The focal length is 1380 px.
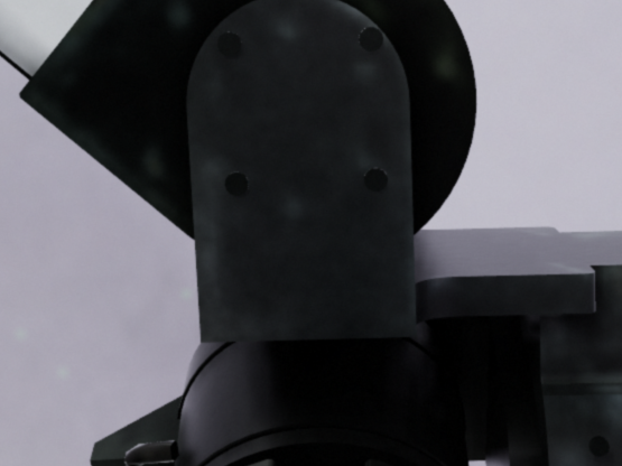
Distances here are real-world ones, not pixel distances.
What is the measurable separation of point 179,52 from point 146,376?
1.194 ft

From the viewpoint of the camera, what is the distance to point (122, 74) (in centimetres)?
22.3

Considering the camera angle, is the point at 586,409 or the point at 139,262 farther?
the point at 139,262

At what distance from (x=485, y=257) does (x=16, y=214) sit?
33.0cm

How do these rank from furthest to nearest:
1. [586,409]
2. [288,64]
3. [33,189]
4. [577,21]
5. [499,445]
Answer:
[577,21] > [33,189] > [499,445] > [586,409] > [288,64]

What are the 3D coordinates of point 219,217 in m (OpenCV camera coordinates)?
(-0.015, -0.002, 0.220)

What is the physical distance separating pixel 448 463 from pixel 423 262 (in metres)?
0.04

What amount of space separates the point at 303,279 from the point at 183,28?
4.5 cm

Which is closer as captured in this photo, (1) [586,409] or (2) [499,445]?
(1) [586,409]

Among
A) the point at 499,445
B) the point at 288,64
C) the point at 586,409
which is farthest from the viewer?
the point at 499,445

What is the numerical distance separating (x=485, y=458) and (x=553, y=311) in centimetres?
6.9

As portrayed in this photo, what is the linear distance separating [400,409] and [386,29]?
2.69 inches

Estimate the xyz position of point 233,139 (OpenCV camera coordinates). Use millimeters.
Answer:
(-12, -15, 218)

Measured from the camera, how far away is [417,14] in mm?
221

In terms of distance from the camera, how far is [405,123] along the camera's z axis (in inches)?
8.55

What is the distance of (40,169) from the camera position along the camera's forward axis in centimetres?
54.5

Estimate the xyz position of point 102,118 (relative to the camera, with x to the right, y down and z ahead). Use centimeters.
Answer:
(-3.4, -1.9, 22.5)

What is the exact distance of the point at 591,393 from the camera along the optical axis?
0.24m

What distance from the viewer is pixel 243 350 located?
0.26 meters

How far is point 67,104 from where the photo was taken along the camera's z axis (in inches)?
8.83

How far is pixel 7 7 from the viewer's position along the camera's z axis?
22.2cm

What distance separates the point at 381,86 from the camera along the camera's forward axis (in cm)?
21.6

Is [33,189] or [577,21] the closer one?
[33,189]
